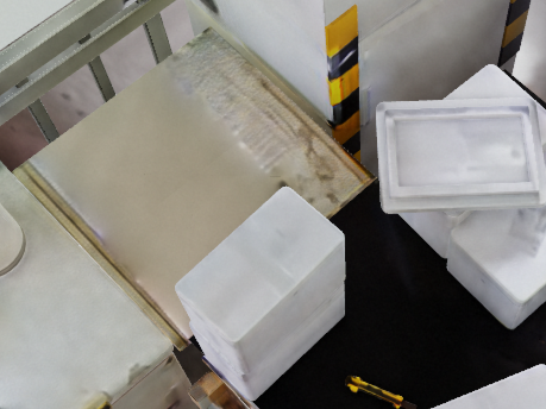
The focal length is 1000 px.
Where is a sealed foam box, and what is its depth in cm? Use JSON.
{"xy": [287, 265], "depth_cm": 179.1}
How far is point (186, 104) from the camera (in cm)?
238.9
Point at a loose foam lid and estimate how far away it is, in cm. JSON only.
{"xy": [425, 171], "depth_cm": 205.1}
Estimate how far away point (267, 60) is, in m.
2.425
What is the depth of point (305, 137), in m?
2.362
